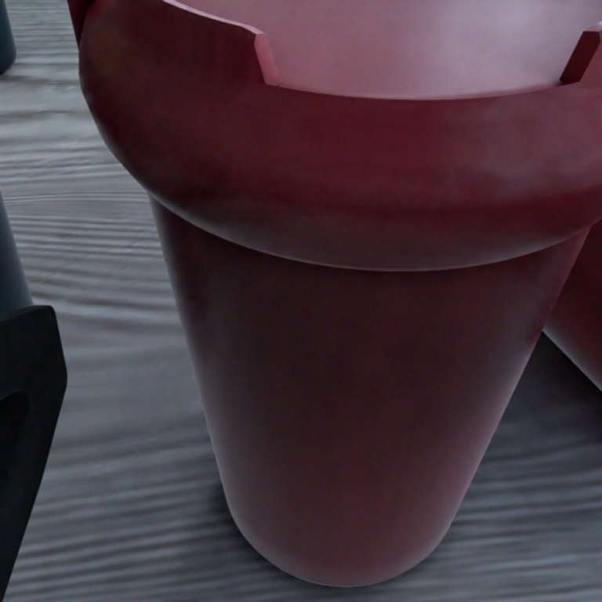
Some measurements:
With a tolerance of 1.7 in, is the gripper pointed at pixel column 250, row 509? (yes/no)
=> No
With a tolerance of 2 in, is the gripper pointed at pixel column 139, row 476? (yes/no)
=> No
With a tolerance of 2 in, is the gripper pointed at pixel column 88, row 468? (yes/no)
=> No
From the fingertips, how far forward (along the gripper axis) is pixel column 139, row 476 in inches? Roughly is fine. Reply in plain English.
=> 2 in forward.
